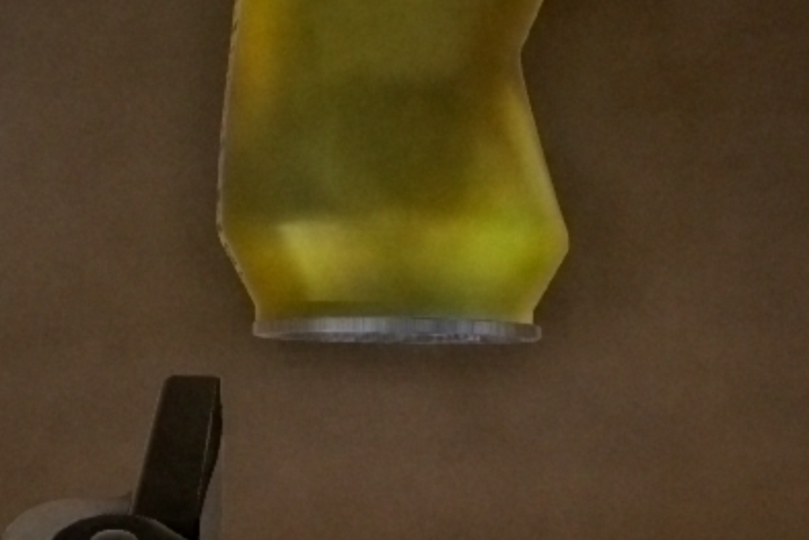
Question: How should I move — left/right, up/down — so the gripper aims at the yellow drink can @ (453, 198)? Tell me briefly.
Answer: 0.8cm to the left and 1.2cm up, then it's aligned.

Question: Depth to the yellow drink can, please. Tell me briefly.
Answer: About 22.1cm from the camera.

Question: the move, not forward, that aims the claw at point (589, 167)? Answer in a sentence.
Answer: That's 2.8cm to the right and 0.1cm up.

